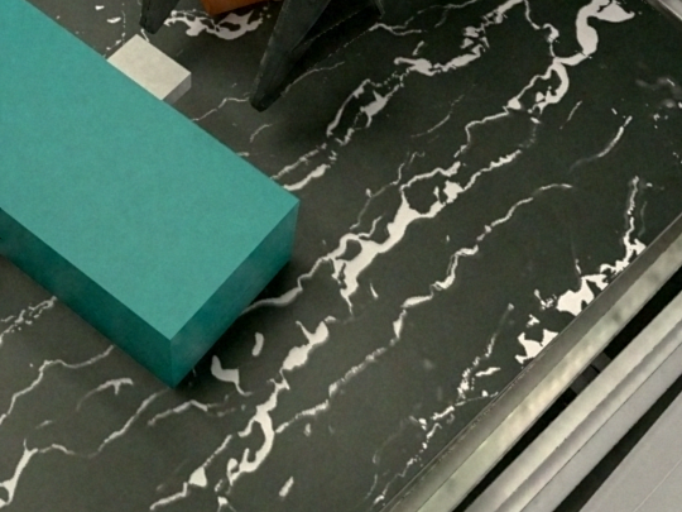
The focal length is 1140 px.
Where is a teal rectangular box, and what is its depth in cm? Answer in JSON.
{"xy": [157, 185], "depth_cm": 50.1}
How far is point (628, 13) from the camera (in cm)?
67.8
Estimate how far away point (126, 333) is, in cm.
49.8
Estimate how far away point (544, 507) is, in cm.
55.3
